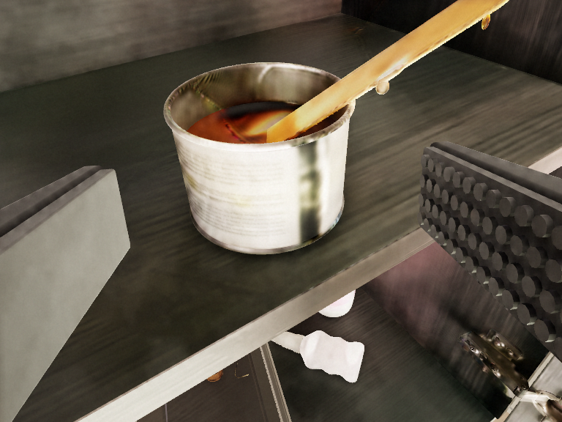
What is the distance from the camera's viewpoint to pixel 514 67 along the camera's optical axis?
274mm

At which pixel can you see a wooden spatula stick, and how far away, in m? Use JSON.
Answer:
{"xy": [380, 71], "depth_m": 0.133}

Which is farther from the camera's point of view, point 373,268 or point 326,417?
point 326,417

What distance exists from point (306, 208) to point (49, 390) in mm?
94

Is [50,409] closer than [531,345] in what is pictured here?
Yes

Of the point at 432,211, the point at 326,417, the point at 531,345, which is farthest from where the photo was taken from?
the point at 326,417

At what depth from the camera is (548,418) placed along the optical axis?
35.4 cm

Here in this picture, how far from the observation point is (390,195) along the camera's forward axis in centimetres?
17.4

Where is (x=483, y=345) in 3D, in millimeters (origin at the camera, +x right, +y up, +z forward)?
(196, -130, 389)

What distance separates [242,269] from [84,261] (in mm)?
75

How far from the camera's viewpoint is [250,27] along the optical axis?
350 millimetres

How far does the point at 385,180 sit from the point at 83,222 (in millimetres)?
138

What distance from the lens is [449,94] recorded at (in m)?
0.248

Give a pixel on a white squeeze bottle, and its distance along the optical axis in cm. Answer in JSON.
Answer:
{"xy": [351, 354], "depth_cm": 46.6}

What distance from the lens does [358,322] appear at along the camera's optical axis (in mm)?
524

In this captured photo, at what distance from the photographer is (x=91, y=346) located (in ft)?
0.404

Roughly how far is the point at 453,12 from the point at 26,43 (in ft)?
0.885

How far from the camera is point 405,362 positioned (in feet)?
1.577

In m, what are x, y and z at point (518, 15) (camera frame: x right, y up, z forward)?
(0.154, 0.127, 0.260)

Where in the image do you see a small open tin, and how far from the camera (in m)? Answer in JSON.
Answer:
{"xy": [243, 193], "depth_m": 0.132}
